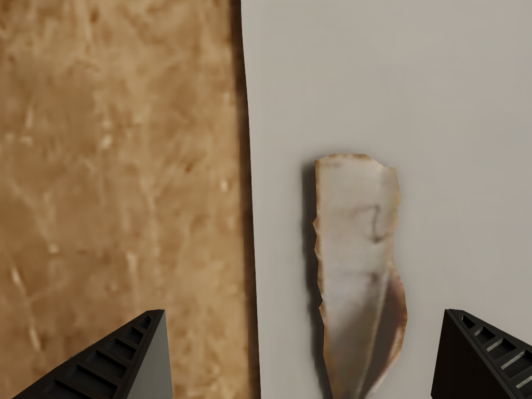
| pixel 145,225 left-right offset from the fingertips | 6.0 cm left. |
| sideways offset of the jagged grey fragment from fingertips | 2.4 cm right. |
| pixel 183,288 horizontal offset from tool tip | 4.5 cm left. |
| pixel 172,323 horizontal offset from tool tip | 4.9 cm left. |
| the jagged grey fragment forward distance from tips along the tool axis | 4.8 cm. |
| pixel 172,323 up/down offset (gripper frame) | 3.3 cm down. |
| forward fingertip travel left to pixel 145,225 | 6.1 cm. |
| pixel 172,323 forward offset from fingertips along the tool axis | 5.1 cm. |
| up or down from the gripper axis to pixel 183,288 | Down. |
